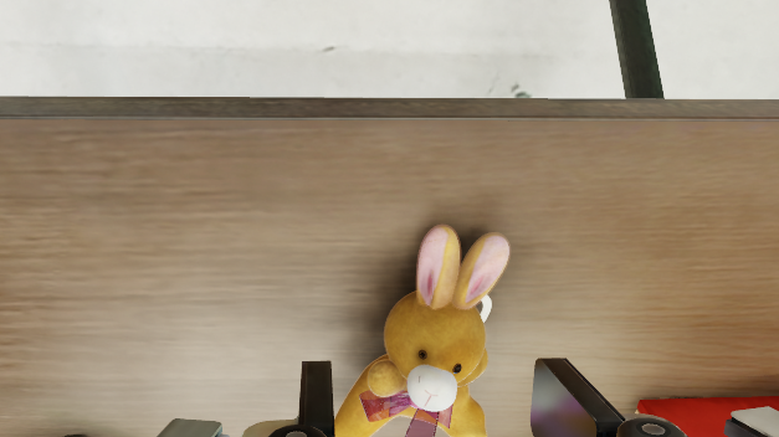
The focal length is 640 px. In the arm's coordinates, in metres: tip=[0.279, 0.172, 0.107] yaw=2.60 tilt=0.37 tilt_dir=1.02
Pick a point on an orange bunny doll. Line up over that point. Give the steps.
Orange bunny doll: at (436, 385)
Where the gripper would land: (404, 257)
Error right in the picture ≈ 0.008 m
Error up in the picture ≈ -0.023 m
Picture right, in the arm's axes = (cos(yaw), sin(yaw)) = (cos(2.60), sin(2.60)) = (-0.857, 0.516)
Picture up, in the arm's axes = (-sin(yaw), cos(yaw)) = (-0.516, -0.857)
Move = error right * picture right + error up * picture up = 0.008 * (-0.857, 0.516) + (-0.023) * (-0.516, -0.857) = (0.005, 0.024) m
Target = tip + move = (0.279, 0.172) + (0.005, 0.024) = (0.284, 0.196) m
Distance to move = sqrt(0.005^2 + 0.024^2) = 0.025 m
Lined up to begin with (within 0.02 m)? 0.025 >= 0.02, so no
